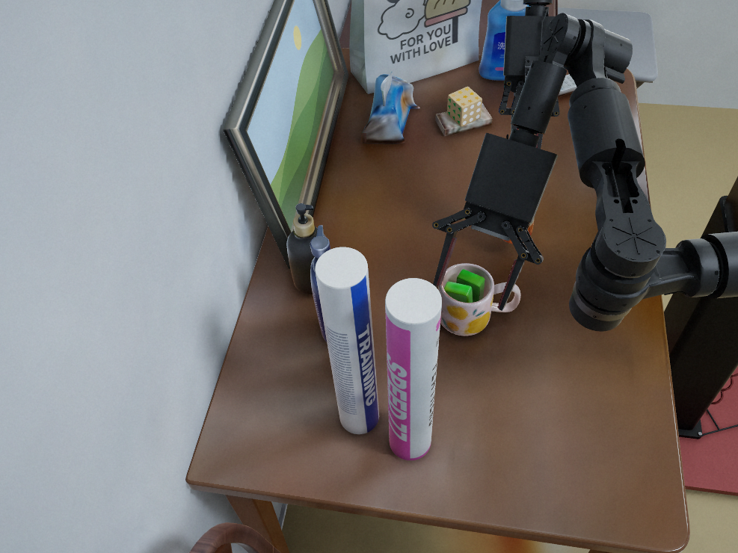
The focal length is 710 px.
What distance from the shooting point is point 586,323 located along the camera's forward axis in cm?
83.9

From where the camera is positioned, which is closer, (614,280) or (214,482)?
(614,280)

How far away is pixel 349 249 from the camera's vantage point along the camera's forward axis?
3.006 ft

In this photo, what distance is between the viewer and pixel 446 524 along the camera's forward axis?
110.3 cm

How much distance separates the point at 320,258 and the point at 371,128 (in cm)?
76.2

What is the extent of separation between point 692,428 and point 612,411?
88.7 cm

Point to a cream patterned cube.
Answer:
[459, 107]

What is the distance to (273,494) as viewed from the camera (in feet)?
3.715

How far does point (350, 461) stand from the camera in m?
1.160

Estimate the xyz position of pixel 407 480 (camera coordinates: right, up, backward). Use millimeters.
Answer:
(62, -325, -1136)

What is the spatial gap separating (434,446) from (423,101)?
889 mm

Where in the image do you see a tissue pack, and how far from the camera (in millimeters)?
[382, 124], 1592 millimeters

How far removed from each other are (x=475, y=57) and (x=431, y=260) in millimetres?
664

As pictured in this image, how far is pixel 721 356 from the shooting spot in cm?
164.7

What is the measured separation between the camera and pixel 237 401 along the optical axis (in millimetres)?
1236

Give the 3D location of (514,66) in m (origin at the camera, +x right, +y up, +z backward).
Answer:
(0.240, 0.345, -1.169)

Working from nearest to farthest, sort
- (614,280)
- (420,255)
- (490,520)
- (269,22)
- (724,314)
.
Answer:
(614,280) < (490,520) < (269,22) < (420,255) < (724,314)

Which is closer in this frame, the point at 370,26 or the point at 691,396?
the point at 370,26

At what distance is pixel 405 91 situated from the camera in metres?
1.657
